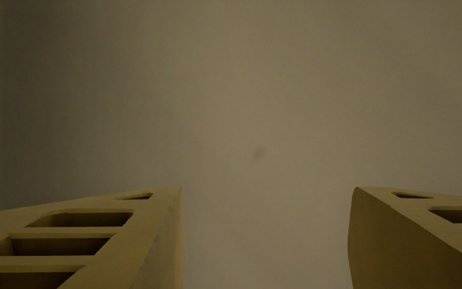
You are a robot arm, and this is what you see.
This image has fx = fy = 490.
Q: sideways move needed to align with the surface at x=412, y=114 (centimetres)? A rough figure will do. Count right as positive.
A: +5
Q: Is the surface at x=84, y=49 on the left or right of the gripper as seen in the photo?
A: left
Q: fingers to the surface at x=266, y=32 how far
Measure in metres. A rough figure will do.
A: 0.08
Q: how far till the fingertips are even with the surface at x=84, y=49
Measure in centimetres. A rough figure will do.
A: 7
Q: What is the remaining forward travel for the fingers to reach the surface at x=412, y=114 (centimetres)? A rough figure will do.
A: 7
